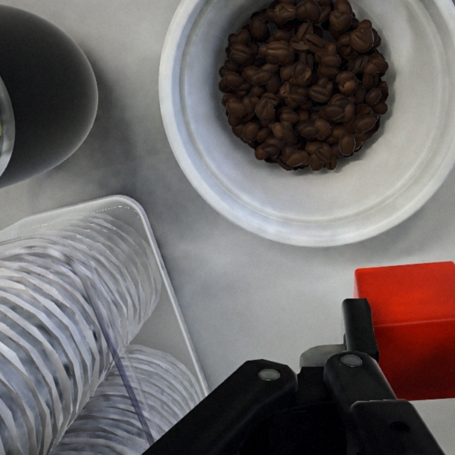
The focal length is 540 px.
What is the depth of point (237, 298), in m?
0.37
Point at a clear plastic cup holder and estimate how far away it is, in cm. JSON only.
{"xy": [120, 288], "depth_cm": 28.7}
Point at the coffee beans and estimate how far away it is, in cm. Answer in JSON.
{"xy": [335, 47], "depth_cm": 28.4}
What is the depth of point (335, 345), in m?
0.14
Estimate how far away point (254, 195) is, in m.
0.30
